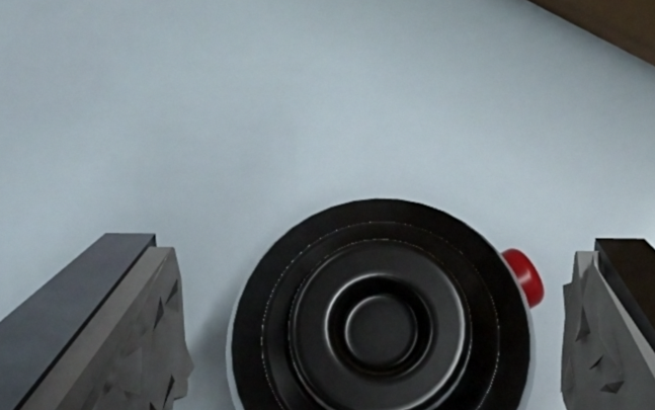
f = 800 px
Tell me which of pixel (x=596, y=18) and the small black flashlight located at (x=402, y=322) sits nearer to the lens.
The small black flashlight located at (x=402, y=322).
Tell me which of pixel (x=128, y=264) and pixel (x=239, y=356) sits nearer to the lens.
Pixel (x=128, y=264).
Please report the distance between the lens and pixel (x=453, y=394). Use m.
~0.085 m.
From the camera, how far is pixel (x=514, y=404) in m?
~0.091 m.
From the camera, how far is pixel (x=448, y=293) in m?
~0.082 m.
Depth of pixel (x=275, y=297) from the viewer in m?
~0.091 m.
